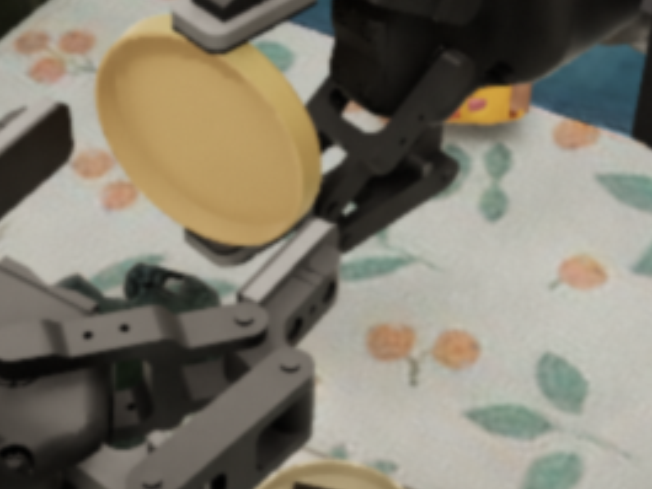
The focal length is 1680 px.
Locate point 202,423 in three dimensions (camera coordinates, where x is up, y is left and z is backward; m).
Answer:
(-0.042, 0.029, -0.390)

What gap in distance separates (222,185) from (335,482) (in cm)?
17.4

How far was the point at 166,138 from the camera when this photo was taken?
1.667 feet

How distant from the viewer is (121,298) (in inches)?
29.14

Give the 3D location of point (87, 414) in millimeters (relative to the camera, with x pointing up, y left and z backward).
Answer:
(-40, 56, -392)

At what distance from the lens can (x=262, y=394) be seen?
397 millimetres

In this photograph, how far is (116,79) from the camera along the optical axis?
50.4 centimetres

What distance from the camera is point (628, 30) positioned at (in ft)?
1.894

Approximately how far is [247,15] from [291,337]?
92 mm

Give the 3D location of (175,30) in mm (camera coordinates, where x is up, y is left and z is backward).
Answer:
(59, 42, -465)

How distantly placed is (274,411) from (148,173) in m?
0.144

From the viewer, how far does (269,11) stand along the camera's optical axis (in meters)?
0.462

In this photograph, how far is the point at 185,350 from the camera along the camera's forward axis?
40.7 centimetres

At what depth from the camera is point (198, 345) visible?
408 mm

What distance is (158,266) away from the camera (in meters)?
0.753

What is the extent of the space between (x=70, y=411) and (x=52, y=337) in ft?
0.062
